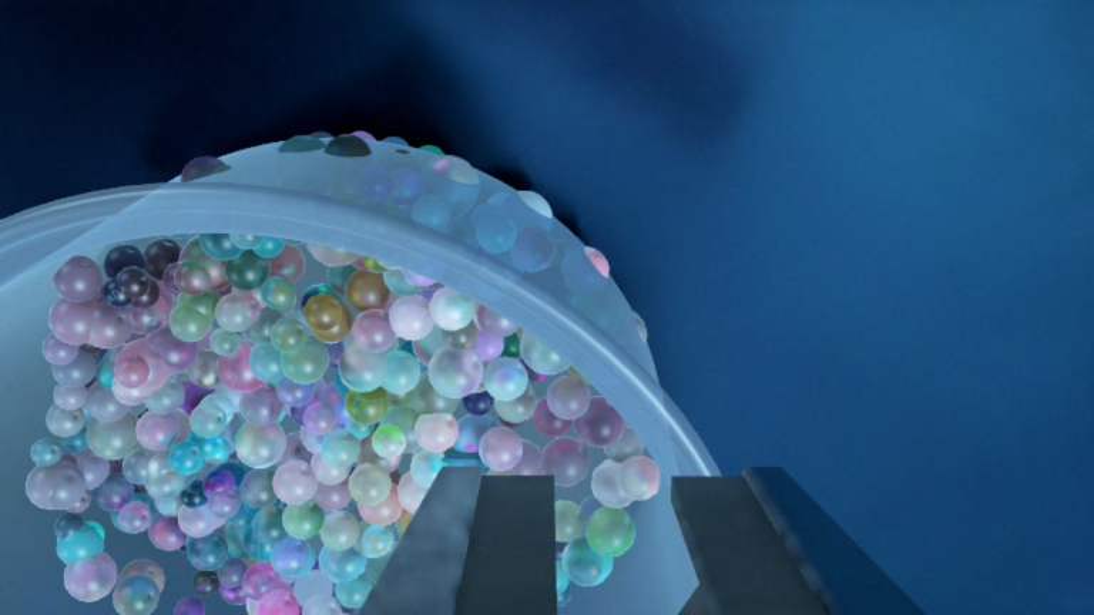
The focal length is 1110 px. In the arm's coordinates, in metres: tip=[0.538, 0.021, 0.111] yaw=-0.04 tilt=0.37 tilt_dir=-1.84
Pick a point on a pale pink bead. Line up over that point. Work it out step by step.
Pale pink bead: at (197, 517)
Where the gripper would land: (622, 394)
Gap right in the picture ≈ -0.082 m
Gap up in the picture ≈ -0.060 m
Picture right, in the arm's axes = (cos(yaw), sin(yaw)) = (cos(-0.04), sin(-0.04)) = (0.999, -0.040)
Picture up, in the arm's axes = (-sin(yaw), cos(yaw)) = (0.040, 0.999)
Move = gap right · picture right + gap up · picture up = -0.082 · (0.999, -0.040) + (-0.060) · (0.040, 0.999) = (-0.084, -0.057) m
Target = tip + move = (0.538, 0.021) + (-0.084, -0.057) = (0.454, -0.036) m
Length of the move = √((-0.084)² + (-0.057)²) = 0.102 m
Lined up to begin with (within 0.02 m)? 0.102 ≥ 0.02, so no
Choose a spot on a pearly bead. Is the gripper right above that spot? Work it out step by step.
Pearly bead: at (269, 442)
Where the gripper would land: (622, 394)
Gap right in the picture ≈ -0.066 m
Gap up in the picture ≈ -0.045 m
Picture right, in the arm's axes = (cos(yaw), sin(yaw)) = (cos(-0.04), sin(-0.04)) = (0.999, -0.040)
Picture up, in the arm's axes = (-sin(yaw), cos(yaw)) = (0.040, 0.999)
Move = gap right · picture right + gap up · picture up = -0.066 · (0.999, -0.040) + (-0.045) · (0.040, 0.999) = (-0.068, -0.042) m
Target = tip + move = (0.538, 0.021) + (-0.068, -0.042) = (0.470, -0.021) m
Length of the move = √((-0.068)² + (-0.042)²) = 0.080 m
Lined up (within 0.02 m)? 0.080 ≥ 0.02, so no
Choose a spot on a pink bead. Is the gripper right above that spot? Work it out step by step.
Pink bead: at (158, 369)
Where the gripper would land: (622, 394)
Gap right in the picture ≈ -0.082 m
Gap up in the picture ≈ -0.025 m (measured in the arm's xy plane; from this camera angle, the point appears above the landing spot)
Picture right, in the arm's axes = (cos(yaw), sin(yaw)) = (cos(-0.04), sin(-0.04)) = (0.999, -0.040)
Picture up, in the arm's axes = (-sin(yaw), cos(yaw)) = (0.040, 0.999)
Move = gap right · picture right + gap up · picture up = -0.082 · (0.999, -0.040) + (-0.025) · (0.040, 0.999) = (-0.083, -0.022) m
Target = tip + move = (0.538, 0.021) + (-0.083, -0.022) = (0.455, -0.001) m
Length of the move = √((-0.083)² + (-0.022)²) = 0.086 m
Lined up (within 0.02 m)? 0.086 ≥ 0.02, so no
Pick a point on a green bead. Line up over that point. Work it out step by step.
Green bead: at (308, 524)
Where the gripper would land: (622, 394)
Gap right in the picture ≈ -0.060 m
Gap up in the picture ≈ -0.061 m
Picture right, in the arm's axes = (cos(yaw), sin(yaw)) = (cos(-0.04), sin(-0.04)) = (0.999, -0.040)
Picture up, in the arm's axes = (-sin(yaw), cos(yaw)) = (0.040, 0.999)
Move = gap right · picture right + gap up · picture up = -0.060 · (0.999, -0.040) + (-0.061) · (0.040, 0.999) = (-0.062, -0.059) m
Target = tip + move = (0.538, 0.021) + (-0.062, -0.059) = (0.476, -0.038) m
Length of the move = √((-0.062)² + (-0.059)²) = 0.086 m
Lined up to begin with (within 0.02 m)? 0.086 ≥ 0.02, so no
